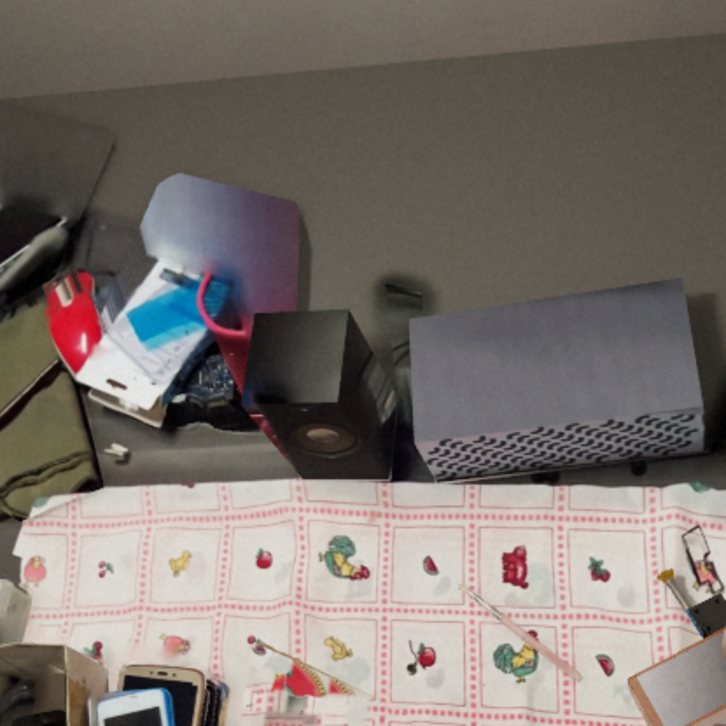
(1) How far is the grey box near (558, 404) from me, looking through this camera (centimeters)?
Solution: around 106.6 cm
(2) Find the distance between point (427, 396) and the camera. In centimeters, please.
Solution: around 110.2 cm
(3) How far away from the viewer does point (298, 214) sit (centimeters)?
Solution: around 132.3 cm
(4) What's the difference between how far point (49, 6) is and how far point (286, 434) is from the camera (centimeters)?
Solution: around 49.7 cm
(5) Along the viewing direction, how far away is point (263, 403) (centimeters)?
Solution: around 105.0 cm
